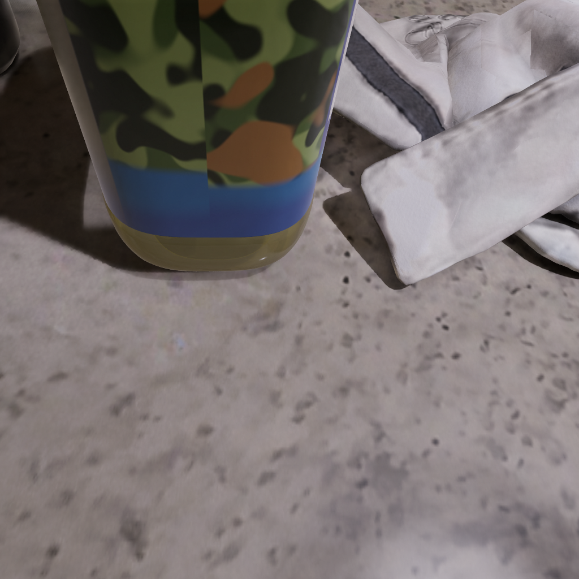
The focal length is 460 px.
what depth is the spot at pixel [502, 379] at approximately 0.160 m
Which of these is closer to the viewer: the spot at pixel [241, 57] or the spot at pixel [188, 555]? the spot at pixel [241, 57]
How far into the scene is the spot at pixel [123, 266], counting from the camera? approximately 0.165 m
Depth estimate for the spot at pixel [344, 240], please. approximately 0.182 m
